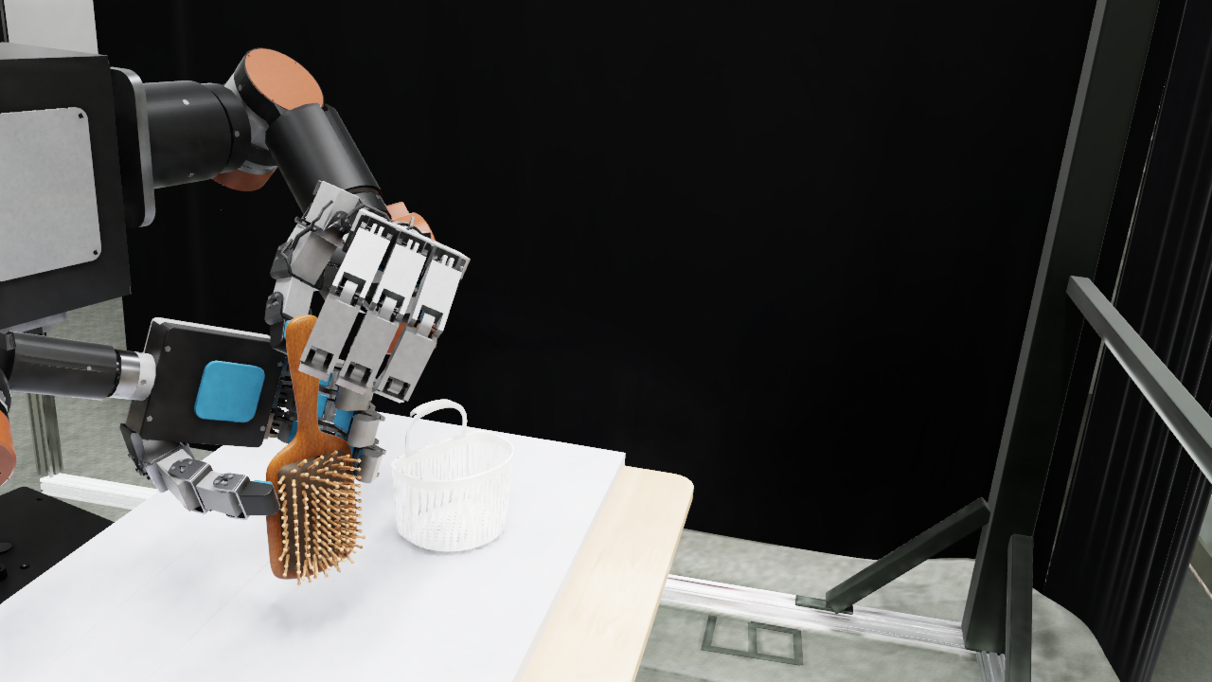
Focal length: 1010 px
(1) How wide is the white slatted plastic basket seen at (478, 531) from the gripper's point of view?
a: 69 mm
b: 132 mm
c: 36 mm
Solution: b
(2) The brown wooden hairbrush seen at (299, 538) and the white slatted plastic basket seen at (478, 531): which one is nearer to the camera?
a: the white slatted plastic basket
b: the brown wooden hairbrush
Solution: b
